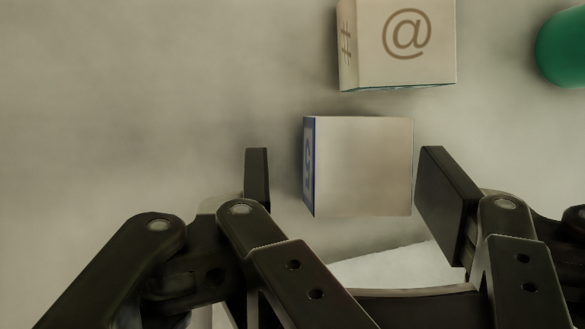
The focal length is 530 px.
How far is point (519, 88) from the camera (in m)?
0.190
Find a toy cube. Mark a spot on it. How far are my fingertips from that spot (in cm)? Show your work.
Where the fingertips would meet: at (340, 171), depth: about 17.4 cm
Toy cube: at (370, 161), depth: about 15.6 cm
Forward = object depth - fingertip depth = 15.6 - 17.4 = -1.8 cm
Right of the fingertips: about 0.7 cm
Down from the fingertips: about -0.3 cm
Straight-line distance = sqrt(forward^2 + right^2 + down^2) = sqrt((-1.8)^2 + 0.7^2 + (-0.3)^2) = 2.0 cm
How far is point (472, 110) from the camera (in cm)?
18.9
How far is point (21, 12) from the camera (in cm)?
17.2
